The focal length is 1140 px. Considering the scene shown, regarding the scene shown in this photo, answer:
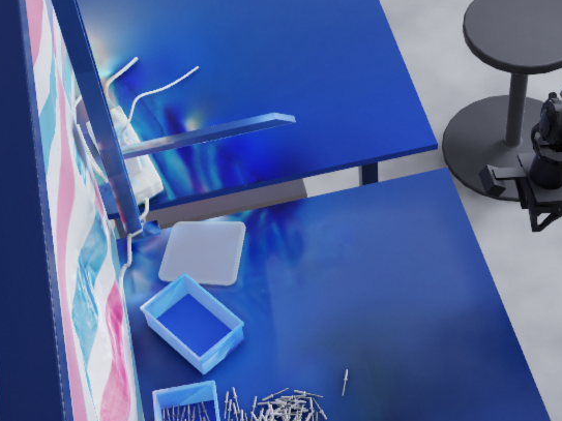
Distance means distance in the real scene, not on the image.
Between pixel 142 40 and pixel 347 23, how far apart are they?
0.41m

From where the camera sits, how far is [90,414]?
1.48m

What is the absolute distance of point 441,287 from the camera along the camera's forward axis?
1.89 m

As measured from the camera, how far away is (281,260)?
76.79 inches

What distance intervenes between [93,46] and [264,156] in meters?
0.47

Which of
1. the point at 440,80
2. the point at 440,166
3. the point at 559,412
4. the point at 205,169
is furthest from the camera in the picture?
the point at 440,80

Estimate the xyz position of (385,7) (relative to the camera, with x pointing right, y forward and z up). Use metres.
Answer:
(0.315, 3.444, 0.613)

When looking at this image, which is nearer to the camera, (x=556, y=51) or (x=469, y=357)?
(x=469, y=357)

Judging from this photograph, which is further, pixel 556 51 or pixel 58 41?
pixel 556 51

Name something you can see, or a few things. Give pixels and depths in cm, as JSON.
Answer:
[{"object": "light grey tray", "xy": [209, 246], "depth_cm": 197.6}, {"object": "blue bin", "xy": [199, 313], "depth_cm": 189.4}]

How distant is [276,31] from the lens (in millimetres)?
2309

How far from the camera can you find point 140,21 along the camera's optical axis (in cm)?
236.0

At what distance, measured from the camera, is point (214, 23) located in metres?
2.34

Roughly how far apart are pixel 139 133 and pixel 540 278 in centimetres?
113.7

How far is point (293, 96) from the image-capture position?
219.1cm

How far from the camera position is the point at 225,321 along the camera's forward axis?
6.128ft

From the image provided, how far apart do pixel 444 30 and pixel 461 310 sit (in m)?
1.67

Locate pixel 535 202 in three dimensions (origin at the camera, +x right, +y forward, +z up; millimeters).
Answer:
(383, 1702, 13)
